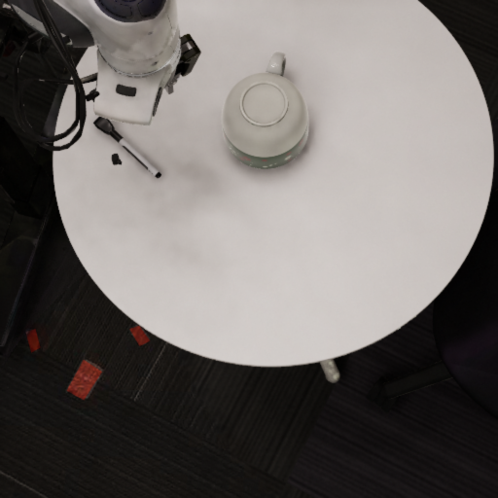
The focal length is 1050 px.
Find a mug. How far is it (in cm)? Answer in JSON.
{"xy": [257, 106], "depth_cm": 137.1}
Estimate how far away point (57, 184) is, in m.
1.450
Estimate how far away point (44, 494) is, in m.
2.055
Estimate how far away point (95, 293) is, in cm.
216.0
